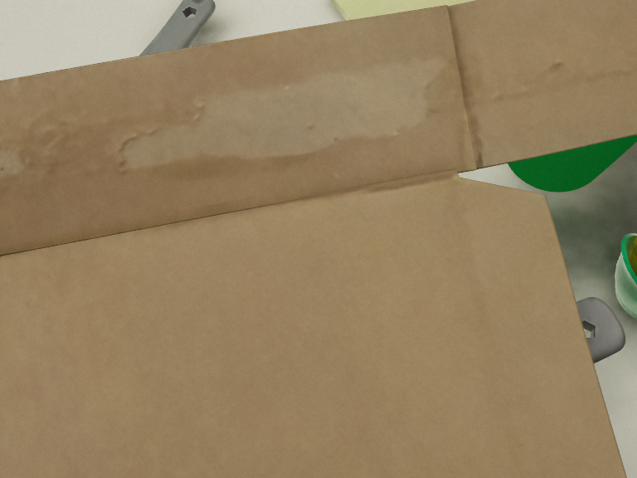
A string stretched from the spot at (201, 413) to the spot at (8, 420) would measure 6.3 centimetres.
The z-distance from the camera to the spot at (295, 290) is 27.4 centimetres.
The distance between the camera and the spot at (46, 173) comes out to 27.8 centimetres.
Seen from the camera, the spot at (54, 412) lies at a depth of 26.5 centimetres.
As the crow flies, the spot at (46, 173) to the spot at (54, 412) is 8.0 centimetres.
